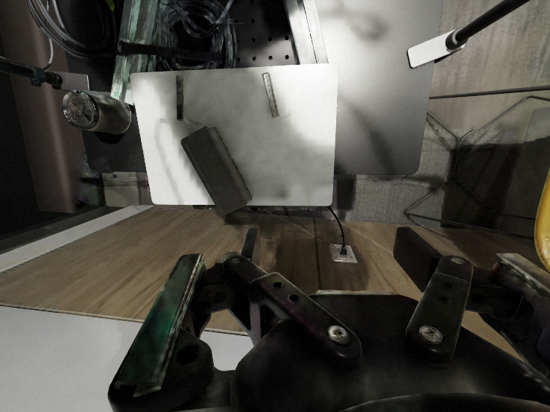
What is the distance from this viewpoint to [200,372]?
0.06 meters

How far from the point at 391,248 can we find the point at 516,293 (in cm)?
99.8

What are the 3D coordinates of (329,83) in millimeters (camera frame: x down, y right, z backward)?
(-168, 75, -338)

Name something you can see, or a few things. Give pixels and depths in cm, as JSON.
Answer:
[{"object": "dark grey cable coil", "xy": [205, 10], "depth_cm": 36.0}, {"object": "grey rectangular block", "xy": [220, 168], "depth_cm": 36.2}, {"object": "yellow chair", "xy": [547, 220], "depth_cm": 52.4}, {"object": "metal cup", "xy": [112, 117], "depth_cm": 40.3}, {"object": "small white board", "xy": [292, 165], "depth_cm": 37.7}]

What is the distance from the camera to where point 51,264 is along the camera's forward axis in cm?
78.6

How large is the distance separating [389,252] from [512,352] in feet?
1.57

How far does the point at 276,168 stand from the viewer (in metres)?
0.38

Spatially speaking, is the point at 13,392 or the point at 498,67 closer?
the point at 13,392

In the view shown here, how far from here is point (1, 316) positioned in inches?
22.16

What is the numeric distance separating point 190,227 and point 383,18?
1.03m

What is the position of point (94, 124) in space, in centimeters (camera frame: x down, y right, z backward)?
(-12.3, -27.5, -38.1)

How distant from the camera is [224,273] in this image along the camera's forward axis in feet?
0.36

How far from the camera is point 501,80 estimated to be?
43.51 inches

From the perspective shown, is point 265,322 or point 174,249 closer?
point 265,322

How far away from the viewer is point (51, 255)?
84.2 centimetres

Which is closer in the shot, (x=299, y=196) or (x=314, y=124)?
(x=314, y=124)

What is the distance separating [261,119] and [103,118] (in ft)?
0.81

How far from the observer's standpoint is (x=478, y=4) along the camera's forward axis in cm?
104.9
